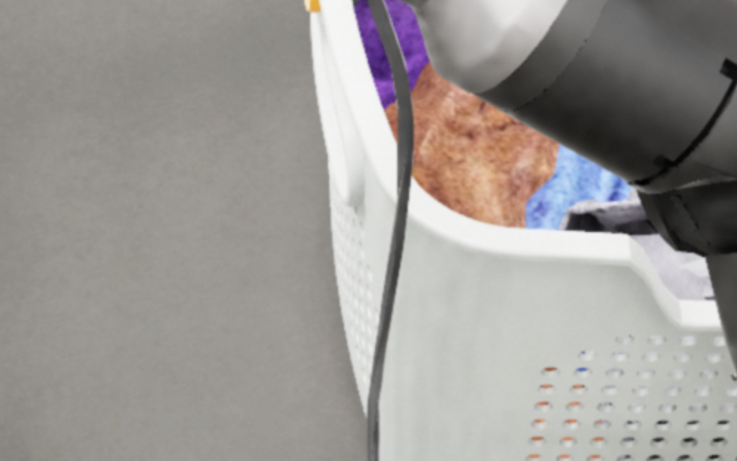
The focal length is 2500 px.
1. what depth is the spot at pixel column 566, row 36 at
A rough figure will do.
59 centimetres
2. What distance separates the spot at pixel column 36, row 114 from the grey perforated laundry basket near column 439, row 405? A rough figure will do.
27 centimetres
3. Give me the range from the camera to the grey perforated laundry basket near column 439, row 405. A rough figure will do.
83 centimetres
4. How far is the spot at pixel column 606, row 148 from where the picture was taken? A rough figure will do.
61 centimetres
